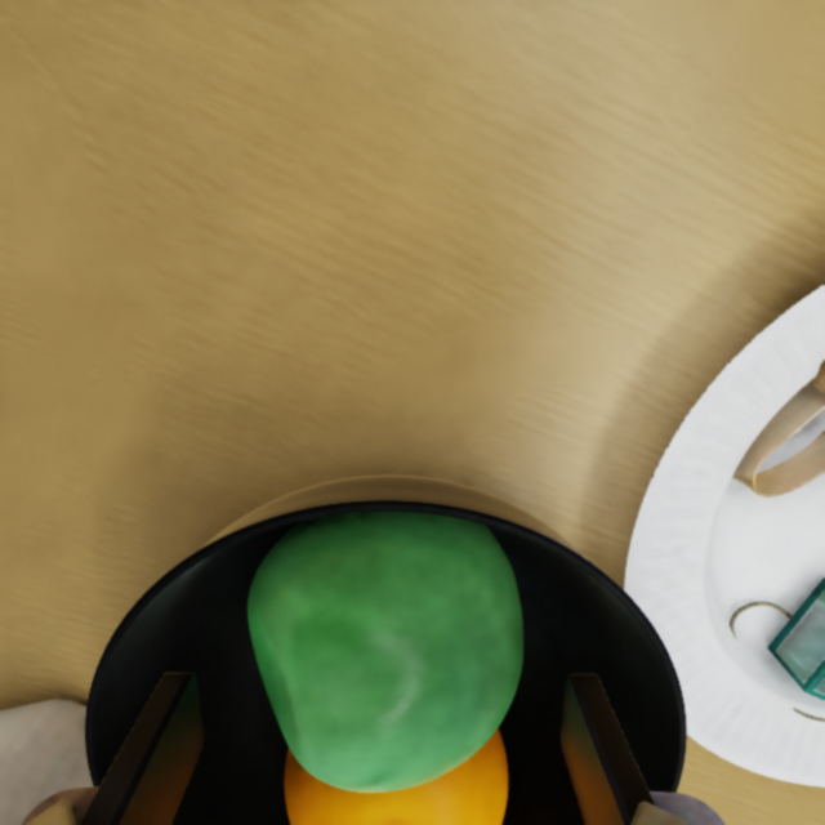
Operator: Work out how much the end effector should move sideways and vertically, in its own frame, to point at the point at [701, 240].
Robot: 101 mm to the right, then 104 mm up
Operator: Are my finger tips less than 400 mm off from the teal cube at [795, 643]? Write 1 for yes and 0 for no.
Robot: 1
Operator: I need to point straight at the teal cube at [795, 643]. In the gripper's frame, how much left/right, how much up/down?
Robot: 155 mm to the right, then 45 mm down
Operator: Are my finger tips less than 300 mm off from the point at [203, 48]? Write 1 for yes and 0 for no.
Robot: 1
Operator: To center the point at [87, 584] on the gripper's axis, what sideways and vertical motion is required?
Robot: 120 mm to the left, then 24 mm down
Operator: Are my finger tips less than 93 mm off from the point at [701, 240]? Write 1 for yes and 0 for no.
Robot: 0
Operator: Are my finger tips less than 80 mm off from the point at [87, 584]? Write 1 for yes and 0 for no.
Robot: 0
